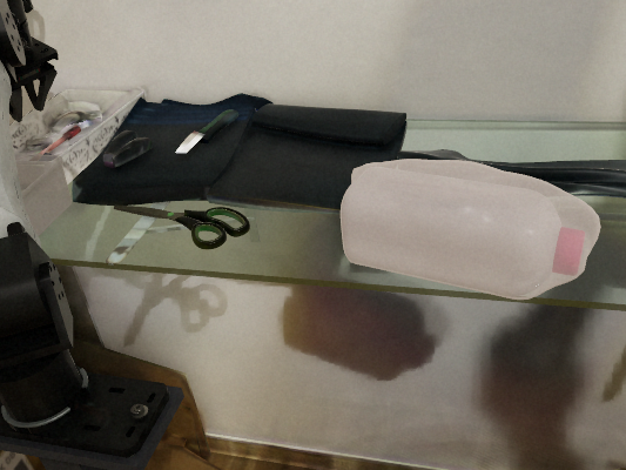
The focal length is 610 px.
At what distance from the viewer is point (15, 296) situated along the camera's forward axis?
0.469m

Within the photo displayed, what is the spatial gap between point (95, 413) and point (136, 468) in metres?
0.066

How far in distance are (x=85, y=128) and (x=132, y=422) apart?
0.683m

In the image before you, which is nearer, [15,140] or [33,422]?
[33,422]

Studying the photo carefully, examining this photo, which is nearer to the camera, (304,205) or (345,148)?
(304,205)

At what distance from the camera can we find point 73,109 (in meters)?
1.102

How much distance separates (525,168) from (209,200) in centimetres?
40.2

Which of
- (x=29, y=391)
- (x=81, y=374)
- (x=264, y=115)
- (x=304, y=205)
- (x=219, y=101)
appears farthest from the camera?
(x=219, y=101)

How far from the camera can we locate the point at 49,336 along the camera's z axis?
0.496m

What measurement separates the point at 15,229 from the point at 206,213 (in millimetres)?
301

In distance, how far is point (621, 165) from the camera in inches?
29.21

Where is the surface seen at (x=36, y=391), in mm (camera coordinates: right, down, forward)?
(-219, 124, 491)

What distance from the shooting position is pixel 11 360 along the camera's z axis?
48.3 cm

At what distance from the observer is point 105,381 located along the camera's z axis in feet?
1.800

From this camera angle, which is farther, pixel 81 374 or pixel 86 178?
pixel 86 178

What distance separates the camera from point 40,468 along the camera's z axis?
1.594 meters

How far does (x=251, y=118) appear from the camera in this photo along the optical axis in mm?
975

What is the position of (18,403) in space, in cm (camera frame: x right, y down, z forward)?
(-23.5, 13.4, 49.4)

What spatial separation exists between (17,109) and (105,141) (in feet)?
0.418

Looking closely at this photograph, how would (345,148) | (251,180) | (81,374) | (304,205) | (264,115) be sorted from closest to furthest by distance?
(81,374) < (304,205) < (251,180) < (345,148) < (264,115)

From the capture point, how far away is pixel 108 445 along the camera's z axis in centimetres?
49.0

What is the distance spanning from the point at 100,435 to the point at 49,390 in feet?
0.178

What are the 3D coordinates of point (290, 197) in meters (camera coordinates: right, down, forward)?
(-0.028, -0.047, 0.768)
